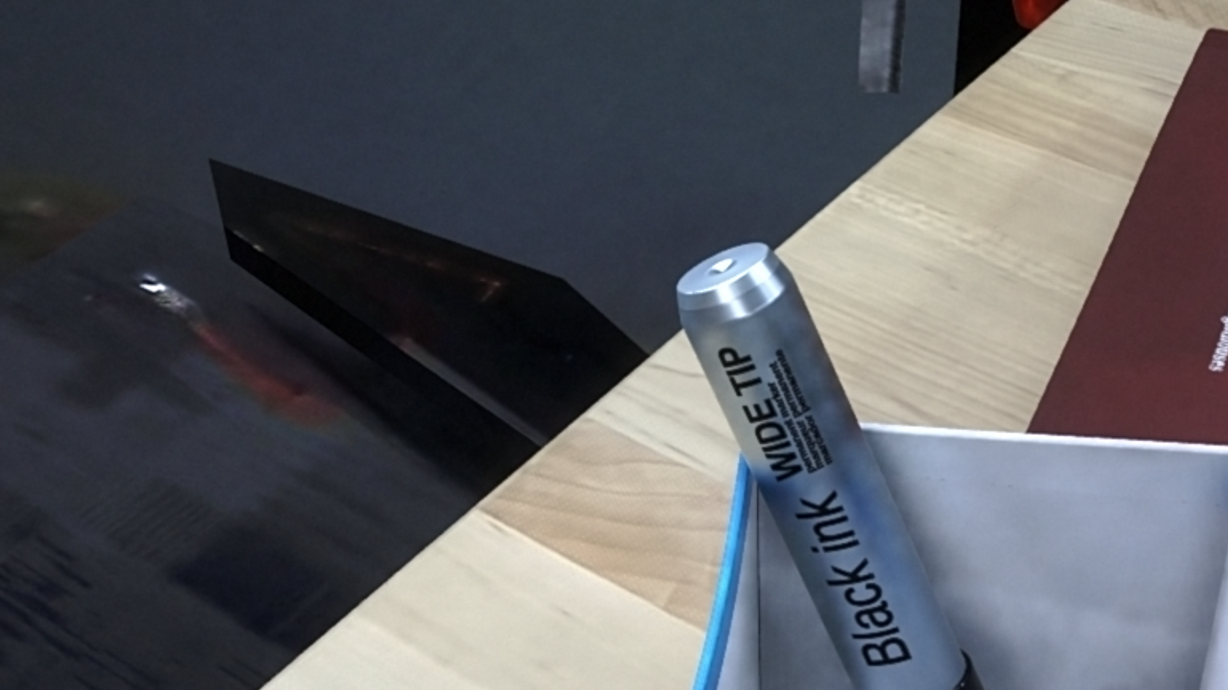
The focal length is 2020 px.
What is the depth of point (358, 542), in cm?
175.6
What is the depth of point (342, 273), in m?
1.800
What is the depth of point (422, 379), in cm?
171.5
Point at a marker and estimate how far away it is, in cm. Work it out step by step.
Position in the image: (804, 483)
Edges: (766, 506), (873, 456)
Span in pixels = √((873 - 766)² + (506 - 456)²) = 118 px
Actual span ≈ 2.1 cm
Depth = focal length × actual span / span in pixels = 2020 × 2.1 / 118 = 35.9 cm
